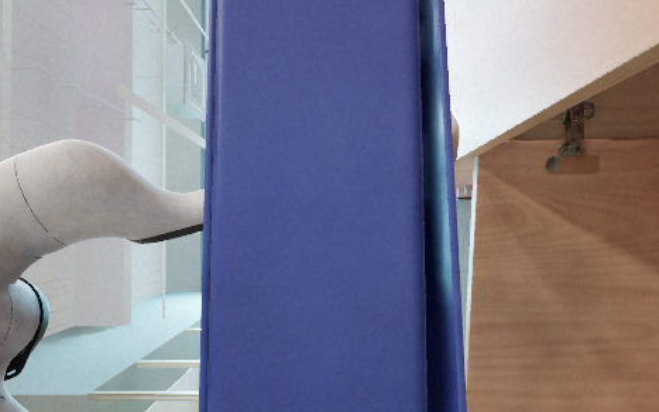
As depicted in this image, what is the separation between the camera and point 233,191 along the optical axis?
7.0 cm

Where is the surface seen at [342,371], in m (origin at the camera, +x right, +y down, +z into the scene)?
(0.002, 0.024, 0.069)

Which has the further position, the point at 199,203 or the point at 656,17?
the point at 199,203

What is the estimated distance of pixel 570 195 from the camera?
2.028ft

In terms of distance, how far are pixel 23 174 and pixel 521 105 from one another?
0.475m

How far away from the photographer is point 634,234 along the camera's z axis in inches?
24.63

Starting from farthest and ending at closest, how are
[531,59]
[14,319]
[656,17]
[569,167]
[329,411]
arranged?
[569,167] > [14,319] > [531,59] > [656,17] > [329,411]

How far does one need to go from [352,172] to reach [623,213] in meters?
0.665

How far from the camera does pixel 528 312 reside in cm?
64.5

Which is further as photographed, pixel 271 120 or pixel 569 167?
pixel 569 167

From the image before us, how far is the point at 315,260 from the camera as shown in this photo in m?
0.070

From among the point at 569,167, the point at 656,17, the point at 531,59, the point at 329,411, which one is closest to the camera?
the point at 329,411

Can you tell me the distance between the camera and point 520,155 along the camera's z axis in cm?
61.0

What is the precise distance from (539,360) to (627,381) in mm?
125

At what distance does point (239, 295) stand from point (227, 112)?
0.089ft

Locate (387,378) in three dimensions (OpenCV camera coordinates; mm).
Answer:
(8, 25, 69)

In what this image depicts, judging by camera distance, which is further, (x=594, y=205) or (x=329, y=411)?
(x=594, y=205)

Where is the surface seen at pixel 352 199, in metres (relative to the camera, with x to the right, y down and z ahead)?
(0.003, -0.001, 0.071)

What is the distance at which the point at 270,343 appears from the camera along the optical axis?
6.9 centimetres

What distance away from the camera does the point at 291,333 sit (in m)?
0.069

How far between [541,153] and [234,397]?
61.6 centimetres

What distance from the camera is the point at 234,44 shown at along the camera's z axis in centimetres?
7.2
